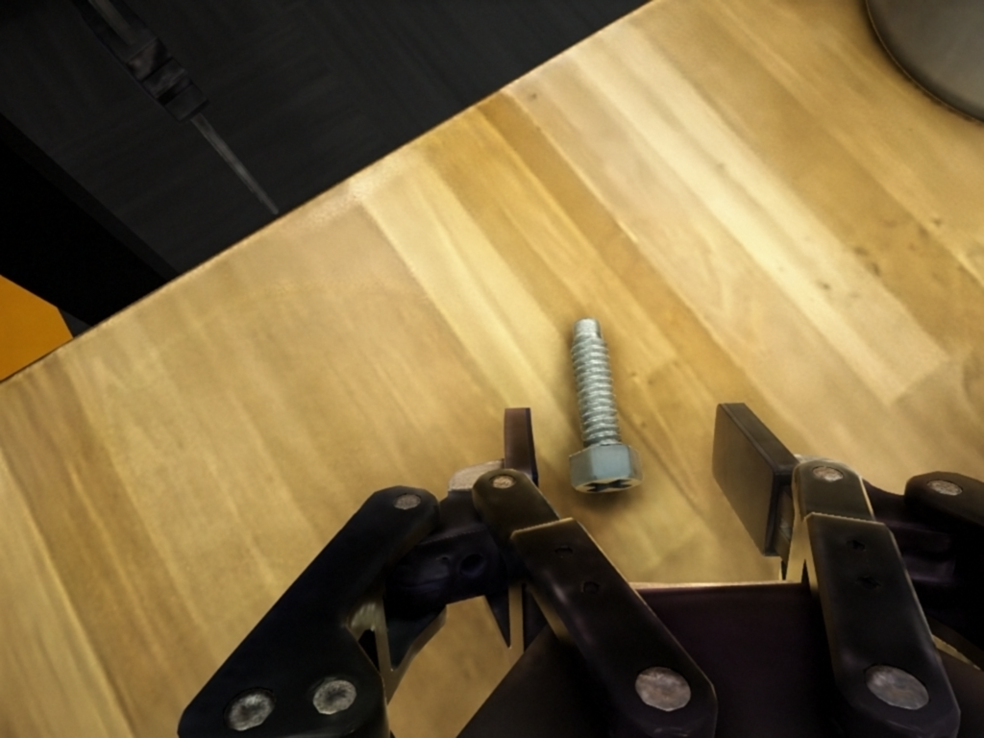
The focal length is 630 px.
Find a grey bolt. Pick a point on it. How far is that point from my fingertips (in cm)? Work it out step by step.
Where the fingertips would meet: pixel (620, 434), depth ≈ 17.1 cm
Grey bolt: pixel (602, 437), depth ≈ 17.6 cm
Forward = object depth − fingertip depth = 17.6 − 17.1 = 0.5 cm
Right of the fingertips ≈ -0.4 cm
Down from the fingertips ≈ 0.1 cm
Total distance = √(forward² + right² + down²) = √(0.5² + (-0.4)² + 0.1²) = 0.6 cm
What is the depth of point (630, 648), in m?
0.08
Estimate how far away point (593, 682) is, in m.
0.07
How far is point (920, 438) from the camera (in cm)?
18.8
